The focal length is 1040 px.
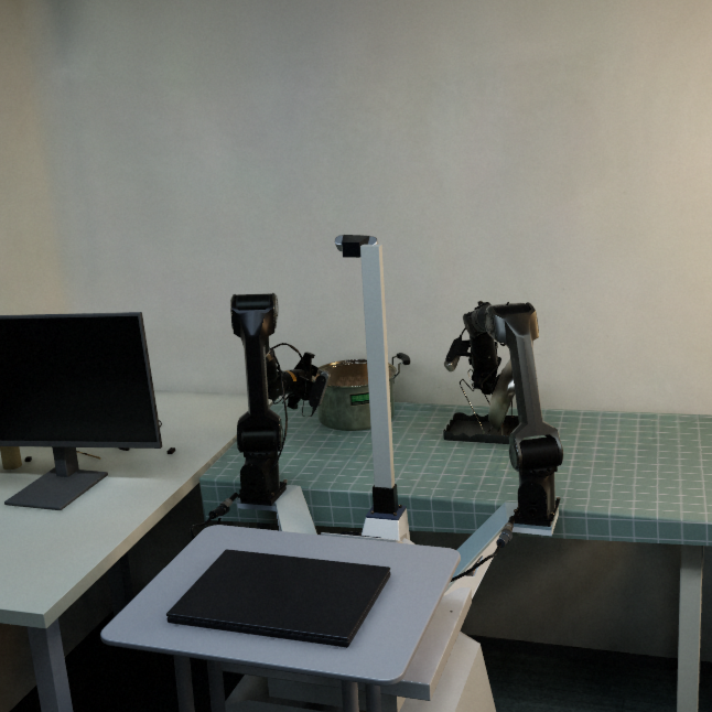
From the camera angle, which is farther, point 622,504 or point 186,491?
point 186,491

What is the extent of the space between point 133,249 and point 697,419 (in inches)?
63.23

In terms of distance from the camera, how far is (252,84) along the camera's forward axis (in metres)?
2.735

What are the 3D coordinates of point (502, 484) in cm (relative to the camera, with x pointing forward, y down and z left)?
(232.2, 28.5, -32.4)

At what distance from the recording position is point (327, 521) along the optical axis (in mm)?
2382

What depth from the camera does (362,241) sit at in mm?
2055

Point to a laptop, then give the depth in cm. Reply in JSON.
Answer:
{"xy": [266, 591], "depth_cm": 177.9}

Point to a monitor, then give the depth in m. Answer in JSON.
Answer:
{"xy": [3, 386], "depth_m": 2.420}

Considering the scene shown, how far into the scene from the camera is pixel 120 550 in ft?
7.126

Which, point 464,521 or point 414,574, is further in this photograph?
point 464,521

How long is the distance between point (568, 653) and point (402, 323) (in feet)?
3.435

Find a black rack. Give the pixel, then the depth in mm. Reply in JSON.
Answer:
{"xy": [468, 431], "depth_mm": 2626}

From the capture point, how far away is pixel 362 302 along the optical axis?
2.829m

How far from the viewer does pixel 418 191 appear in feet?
8.818

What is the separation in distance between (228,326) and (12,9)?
1030 mm

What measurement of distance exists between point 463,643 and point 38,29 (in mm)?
1978

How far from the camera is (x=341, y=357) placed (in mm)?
2898

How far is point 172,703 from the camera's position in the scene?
2872mm

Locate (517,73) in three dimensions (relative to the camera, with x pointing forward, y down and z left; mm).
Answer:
(2524, -686, -392)

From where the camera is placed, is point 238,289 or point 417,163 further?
point 238,289
